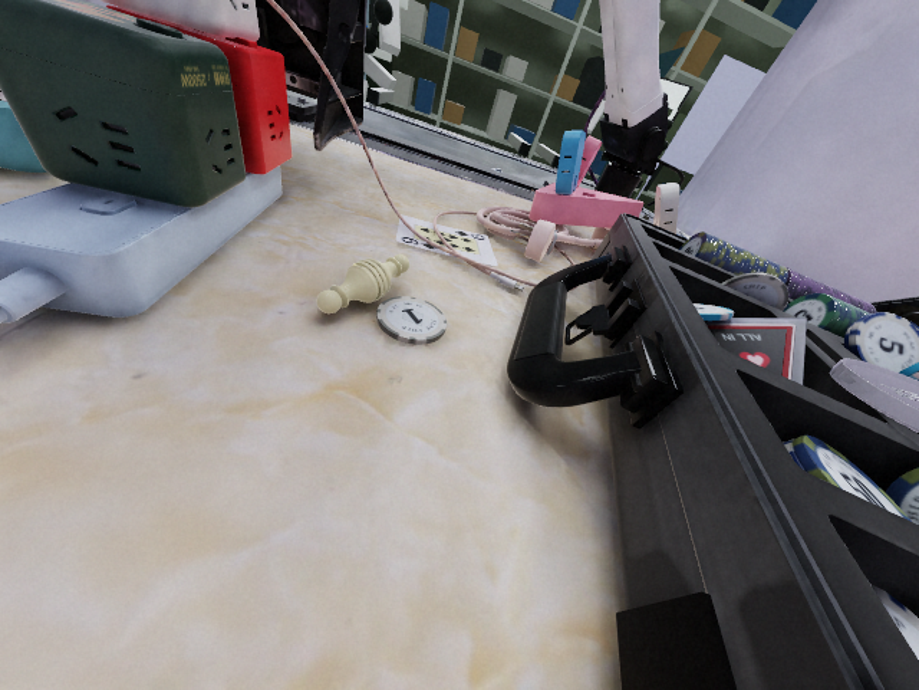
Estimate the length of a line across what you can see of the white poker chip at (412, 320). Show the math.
True size: about 4.0 cm
Opposite edges: (376, 320), (446, 320)
Size in the image = 446 - 376 = 70 px
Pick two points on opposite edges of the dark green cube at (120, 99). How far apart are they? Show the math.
True size: about 6.6 cm
Opposite edges: (101, 189), (138, 18)
Size in the image = sqrt((138 - 101)^2 + (189 - 18)^2) = 175 px
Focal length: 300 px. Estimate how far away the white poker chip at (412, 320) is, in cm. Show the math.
Depth = focal length * true size / size in the image = 300 * 4.0 / 70 = 17.1 cm
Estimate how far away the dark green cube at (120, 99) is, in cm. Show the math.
Depth = focal length * true size / size in the image = 300 * 6.6 / 175 = 11.3 cm
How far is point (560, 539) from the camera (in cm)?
10.4
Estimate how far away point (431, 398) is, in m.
0.13
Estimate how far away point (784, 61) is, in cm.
60.4
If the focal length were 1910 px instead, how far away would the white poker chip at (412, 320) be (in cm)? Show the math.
Depth = focal length * true size / size in the image = 1910 * 4.0 / 70 = 109.1 cm
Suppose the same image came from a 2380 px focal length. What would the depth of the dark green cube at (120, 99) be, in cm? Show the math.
Depth = focal length * true size / size in the image = 2380 * 6.6 / 175 = 89.8 cm
